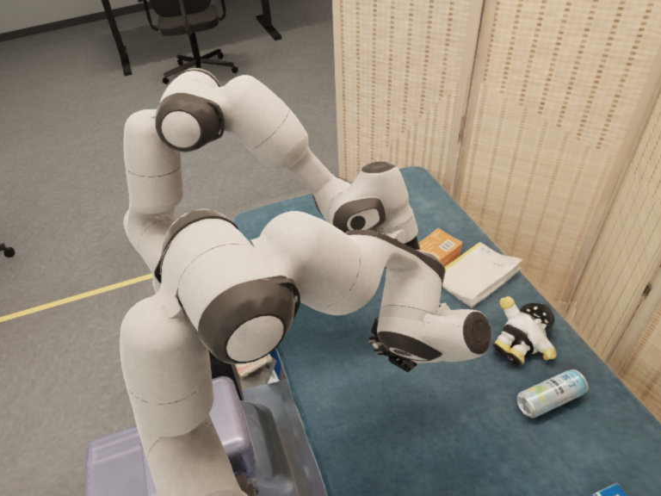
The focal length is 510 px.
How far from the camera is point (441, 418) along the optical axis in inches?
46.14

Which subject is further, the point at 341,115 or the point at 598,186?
the point at 341,115

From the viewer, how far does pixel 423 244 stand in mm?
1508

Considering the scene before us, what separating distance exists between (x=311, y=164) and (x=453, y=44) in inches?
30.41

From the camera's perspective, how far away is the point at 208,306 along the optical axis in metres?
0.534

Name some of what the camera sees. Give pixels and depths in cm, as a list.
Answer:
- light blue drink can [534, 405]: 113.0 cm
- white notebook [462, 279]: 145.6 cm

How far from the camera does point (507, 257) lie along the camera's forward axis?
1.495 meters

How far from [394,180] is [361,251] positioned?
0.415 metres

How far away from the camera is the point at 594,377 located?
1.233m

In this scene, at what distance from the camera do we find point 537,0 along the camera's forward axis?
1448 mm

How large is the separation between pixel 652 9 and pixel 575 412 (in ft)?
3.254

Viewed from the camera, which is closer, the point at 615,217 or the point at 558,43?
the point at 558,43

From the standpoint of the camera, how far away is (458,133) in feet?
5.808

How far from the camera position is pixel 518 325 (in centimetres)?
126.6

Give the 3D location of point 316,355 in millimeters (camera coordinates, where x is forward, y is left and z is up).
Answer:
(1306, 38, -272)

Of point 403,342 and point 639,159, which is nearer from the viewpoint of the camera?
point 403,342

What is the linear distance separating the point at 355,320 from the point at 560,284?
988 mm

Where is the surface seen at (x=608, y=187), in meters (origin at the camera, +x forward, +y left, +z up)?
(1.662, -0.849, 0.187)
